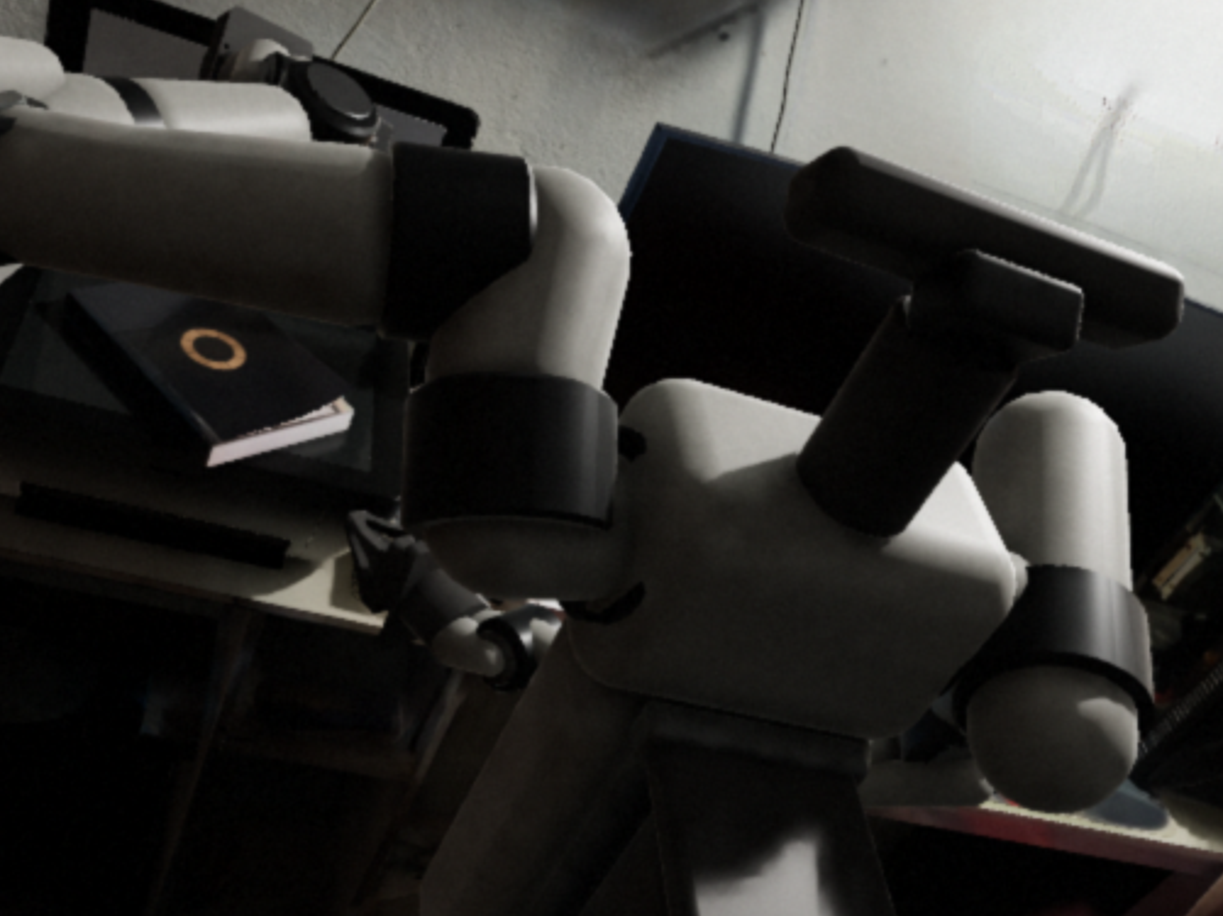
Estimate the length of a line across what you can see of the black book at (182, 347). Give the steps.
Actual span ≈ 22.9 cm
Edge pixels: (105, 285), (298, 441)
Span in pixels = √((298 - 105)² + (441 - 285)²) = 248 px
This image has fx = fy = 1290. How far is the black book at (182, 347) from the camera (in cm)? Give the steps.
Distance = focal length × actual span / span in pixels = 1290 × 22.9 / 248 = 119.1 cm
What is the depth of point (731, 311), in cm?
124.9
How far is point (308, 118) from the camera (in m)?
0.775
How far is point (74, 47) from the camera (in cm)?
108.4
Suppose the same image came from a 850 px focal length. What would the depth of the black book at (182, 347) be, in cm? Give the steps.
Distance = focal length × actual span / span in pixels = 850 × 22.9 / 248 = 78.5 cm
